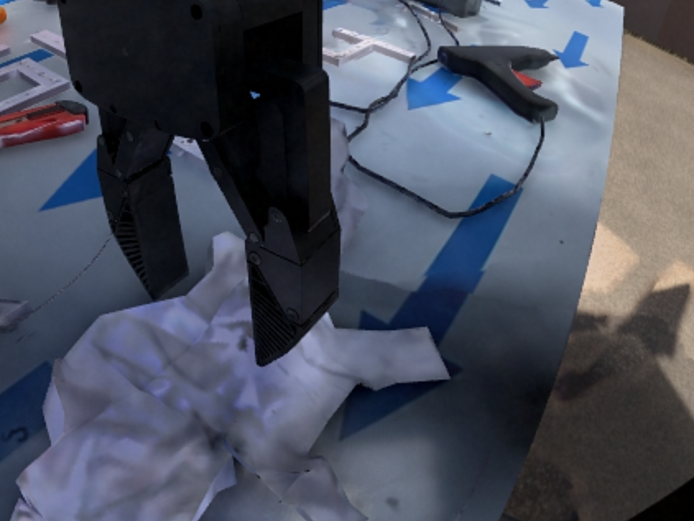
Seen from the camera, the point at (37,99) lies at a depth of 380mm.
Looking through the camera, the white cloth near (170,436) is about 185mm away.
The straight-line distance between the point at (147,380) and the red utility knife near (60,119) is 256mm.
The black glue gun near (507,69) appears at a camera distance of 549mm.
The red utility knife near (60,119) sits 352mm from the camera.
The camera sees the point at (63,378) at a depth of 188mm.
